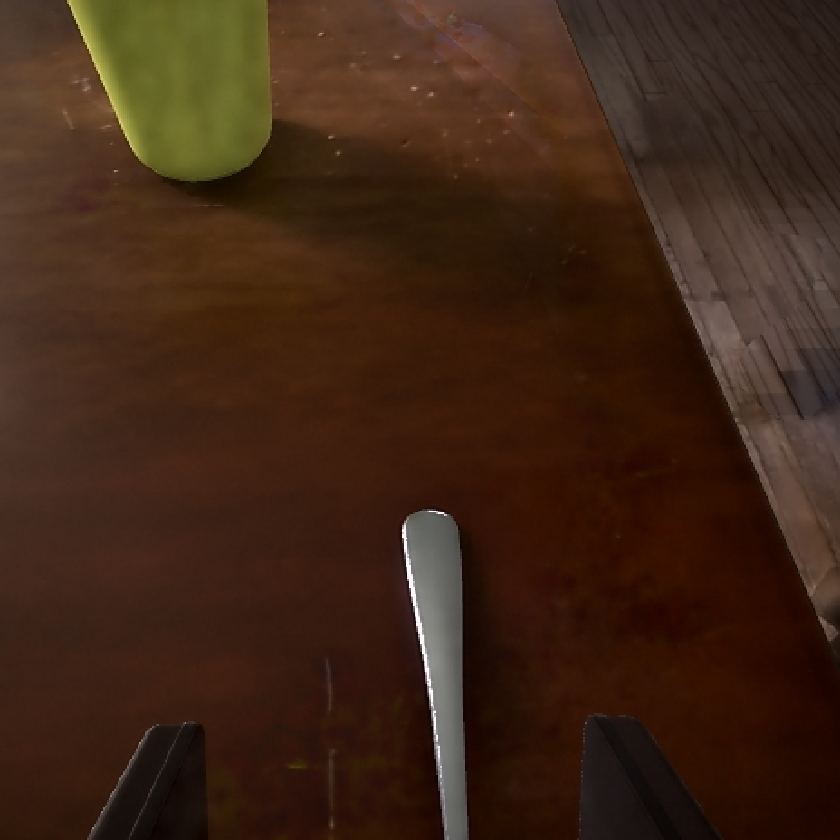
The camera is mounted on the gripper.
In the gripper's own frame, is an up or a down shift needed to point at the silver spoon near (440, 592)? Down
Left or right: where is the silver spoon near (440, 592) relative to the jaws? Right
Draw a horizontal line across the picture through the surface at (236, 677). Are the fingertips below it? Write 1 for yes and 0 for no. 1
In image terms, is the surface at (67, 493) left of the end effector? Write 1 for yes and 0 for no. 1
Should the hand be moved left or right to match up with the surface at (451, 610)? Right
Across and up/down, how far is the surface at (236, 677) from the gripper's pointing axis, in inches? Left by 1.5in and down by 1.2in
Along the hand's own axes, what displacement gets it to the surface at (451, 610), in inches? Right by 0.7in, down by 0.6in and forward by 3.7in
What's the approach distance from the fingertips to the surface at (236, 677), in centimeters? 8.9cm
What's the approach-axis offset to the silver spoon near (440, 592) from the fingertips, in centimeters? 9.8cm
